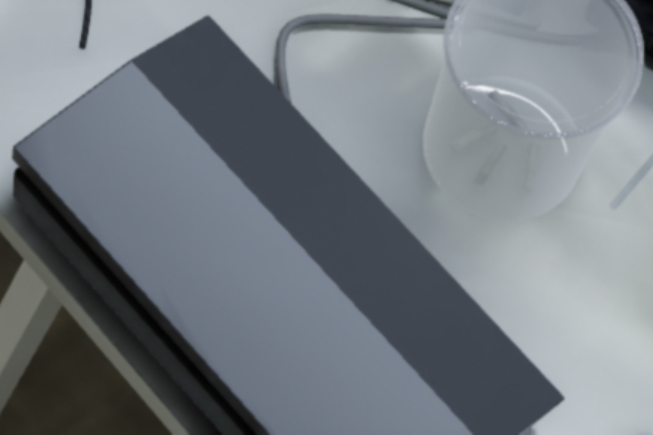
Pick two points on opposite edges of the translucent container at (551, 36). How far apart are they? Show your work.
True size ≈ 10.6 cm
Edges: (443, 34), (599, 137)
Size in pixels = √((599 - 443)² + (137 - 34)²) = 187 px
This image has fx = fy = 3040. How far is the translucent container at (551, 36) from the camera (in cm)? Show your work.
Depth = focal length × true size / size in pixels = 3040 × 10.6 / 187 = 172.3 cm
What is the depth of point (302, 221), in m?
1.698
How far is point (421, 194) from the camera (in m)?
1.769
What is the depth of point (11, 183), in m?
1.748
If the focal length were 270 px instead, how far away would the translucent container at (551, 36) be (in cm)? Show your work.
Depth = focal length × true size / size in pixels = 270 × 10.6 / 187 = 15.3 cm
